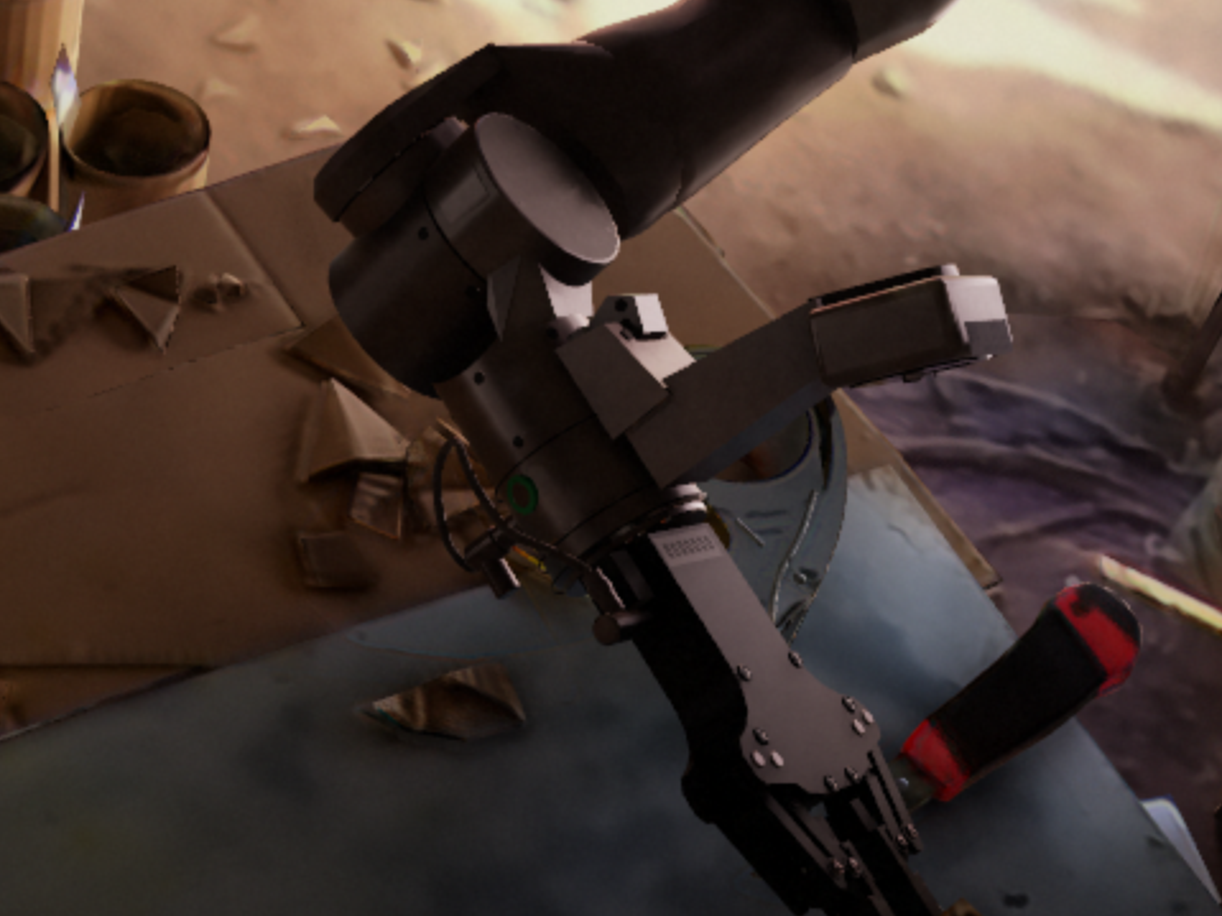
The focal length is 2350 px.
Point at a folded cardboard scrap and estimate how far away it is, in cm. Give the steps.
Location: (483, 697)
Endpoints: (393, 724), (515, 692)
Apparent size = √((515 - 393)² + (724 - 692)²) = 126 px
Real size ≈ 5.3 cm
Depth = focal length × real size / apparent size = 2350 × 5.3 / 126 = 98.8 cm
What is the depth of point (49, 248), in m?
1.117
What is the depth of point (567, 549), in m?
0.760
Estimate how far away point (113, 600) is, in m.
0.986
